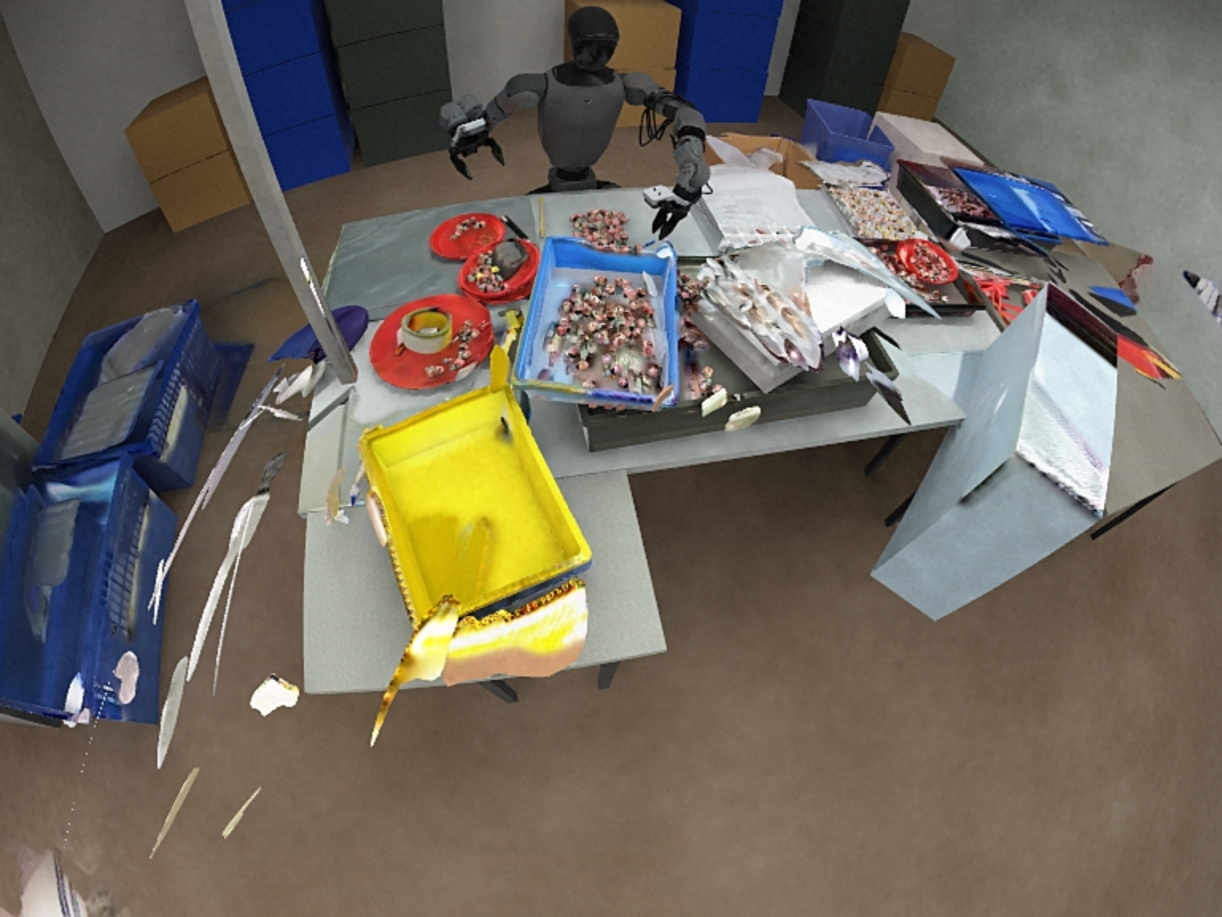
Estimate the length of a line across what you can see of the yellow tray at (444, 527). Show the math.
Physical span ≈ 25.4 cm
Opposite edges: (388, 536), (548, 468)
Apparent span = √((548 − 388)² + (536 − 468)²) = 174 px
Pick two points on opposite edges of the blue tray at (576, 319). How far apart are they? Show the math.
Physical span ≈ 24.4 cm
Opposite edges: (525, 315), (676, 330)
Apparent span = √((676 − 525)² + (330 − 315)²) = 152 px
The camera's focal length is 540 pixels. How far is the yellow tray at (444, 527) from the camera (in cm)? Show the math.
Depth = focal length × physical span / apparent span = 540 × 25.4 / 174 = 78.8 cm
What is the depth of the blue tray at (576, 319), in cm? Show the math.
Depth = focal length × physical span / apparent span = 540 × 24.4 / 152 = 86.7 cm
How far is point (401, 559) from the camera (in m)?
0.709
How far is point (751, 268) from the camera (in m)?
0.913
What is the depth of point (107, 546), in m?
1.122
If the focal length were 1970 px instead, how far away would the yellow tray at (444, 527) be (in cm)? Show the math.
Depth = focal length × physical span / apparent span = 1970 × 25.4 / 174 = 287.6 cm
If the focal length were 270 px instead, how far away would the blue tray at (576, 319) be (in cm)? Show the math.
Depth = focal length × physical span / apparent span = 270 × 24.4 / 152 = 43.3 cm
